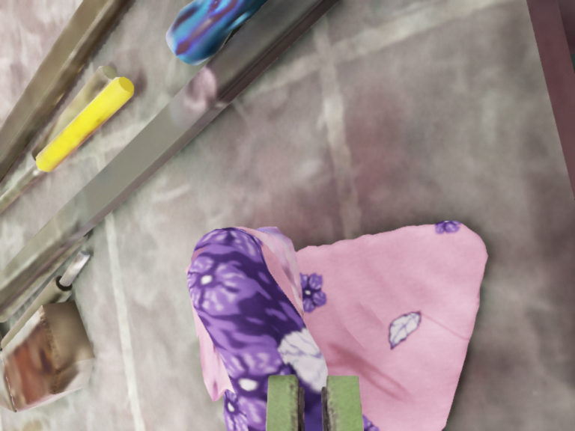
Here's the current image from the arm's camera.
the yellow handled screwdriver at (102, 114) depth (from camera) (cm): 29.7
the rusty block at (56, 335) to the yellow handled screwdriver at (102, 114) straight line (cm): 11.4
greater camera distance (the spot at (278, 352), the rusty block at (56, 335)): rusty block at (56, 335)
the spot at (106, 16) minus the spot at (245, 79) depth (cm): 5.0
the spot at (473, 270)-the spot at (49, 251) closer to camera: spot at (473, 270)
the spot at (193, 51) depth (cm): 25.5
